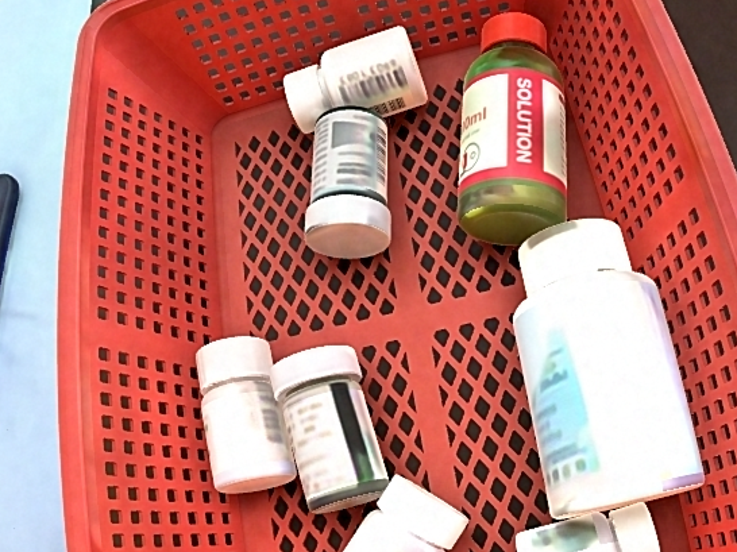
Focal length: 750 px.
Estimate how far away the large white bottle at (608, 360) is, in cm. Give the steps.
Actual size ≈ 4.9 cm
Endpoints: (523, 380), (673, 346)
Apparent size = √((673 - 523)² + (380 - 346)²) = 154 px
Depth = focal length · actual size / apparent size = 750 · 4.9 / 154 = 23.9 cm
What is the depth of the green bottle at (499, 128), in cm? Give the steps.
Actual size ≈ 3.9 cm
Endpoints: (461, 128), (565, 128)
Apparent size = 565 - 461 = 104 px
Depth = focal length · actual size / apparent size = 750 · 3.9 / 104 = 28.1 cm
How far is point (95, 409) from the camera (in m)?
0.234
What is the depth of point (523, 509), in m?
0.260
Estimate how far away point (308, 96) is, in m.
0.302
